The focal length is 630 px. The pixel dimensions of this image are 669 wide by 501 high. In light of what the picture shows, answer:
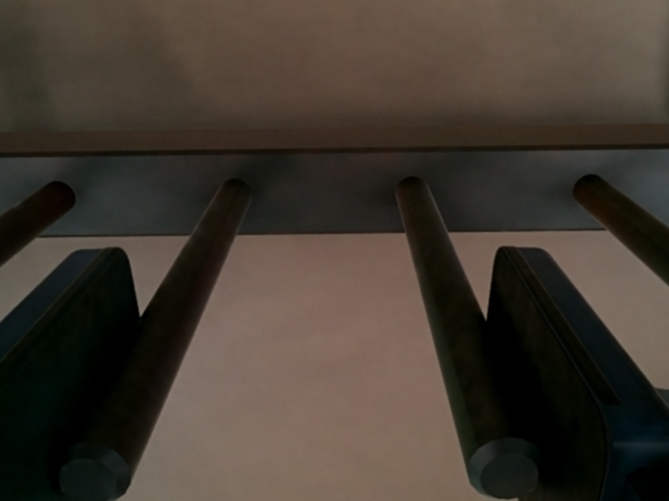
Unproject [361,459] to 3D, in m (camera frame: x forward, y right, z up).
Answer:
(0.230, 0.010, -0.076)

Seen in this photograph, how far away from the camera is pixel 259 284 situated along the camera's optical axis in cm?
20.0

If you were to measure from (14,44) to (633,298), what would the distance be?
0.198 meters

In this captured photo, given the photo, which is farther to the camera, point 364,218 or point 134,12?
point 134,12

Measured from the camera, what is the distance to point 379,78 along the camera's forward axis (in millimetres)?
174

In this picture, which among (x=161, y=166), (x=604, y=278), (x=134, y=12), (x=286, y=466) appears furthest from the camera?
(x=286, y=466)

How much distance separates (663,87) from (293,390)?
0.484ft

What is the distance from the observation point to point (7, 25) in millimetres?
168

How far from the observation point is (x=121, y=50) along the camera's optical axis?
6.72 inches

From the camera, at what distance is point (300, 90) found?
17.5 cm

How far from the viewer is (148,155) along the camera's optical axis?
136 millimetres

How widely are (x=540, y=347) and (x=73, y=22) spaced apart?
6.12 inches

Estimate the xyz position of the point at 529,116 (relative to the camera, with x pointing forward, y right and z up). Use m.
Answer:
(0.178, 0.055, 0.038)

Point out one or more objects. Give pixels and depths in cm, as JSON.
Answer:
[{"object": "brown dish rack", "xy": [416, 169], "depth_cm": 13.7}]

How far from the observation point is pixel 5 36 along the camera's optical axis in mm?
169

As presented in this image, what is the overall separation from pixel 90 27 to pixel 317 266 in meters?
0.093

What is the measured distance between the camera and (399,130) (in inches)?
5.94

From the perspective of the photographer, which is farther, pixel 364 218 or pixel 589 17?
pixel 589 17
